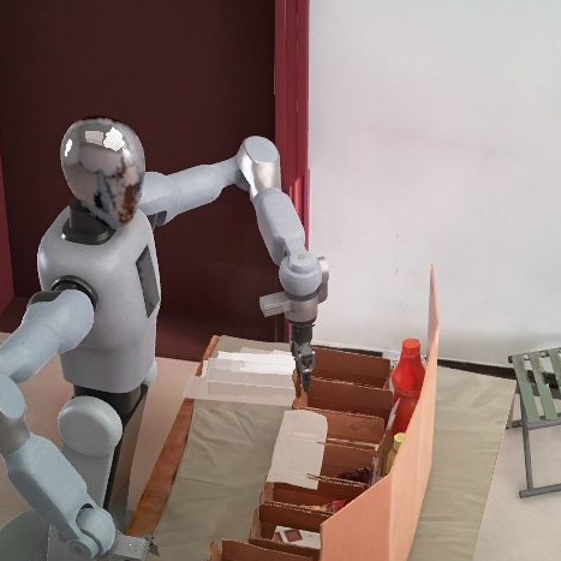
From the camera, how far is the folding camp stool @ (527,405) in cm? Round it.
Roughly 529 centimeters
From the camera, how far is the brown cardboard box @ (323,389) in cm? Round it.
Roughly 470 centimeters
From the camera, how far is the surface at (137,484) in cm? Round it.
Roughly 543 centimeters
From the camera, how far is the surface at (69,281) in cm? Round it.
Roughly 406 centimeters
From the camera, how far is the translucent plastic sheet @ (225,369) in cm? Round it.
Roughly 500 centimeters
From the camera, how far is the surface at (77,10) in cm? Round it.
Roughly 548 centimeters
